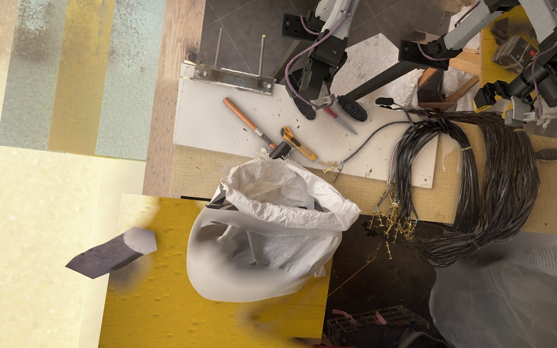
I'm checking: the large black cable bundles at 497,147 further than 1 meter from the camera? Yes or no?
Yes
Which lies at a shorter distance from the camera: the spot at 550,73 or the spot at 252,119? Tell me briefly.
The spot at 550,73, I think.
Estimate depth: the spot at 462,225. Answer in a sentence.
I'd say 1.4 meters.
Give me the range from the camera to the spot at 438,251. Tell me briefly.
About 1.6 meters from the camera.
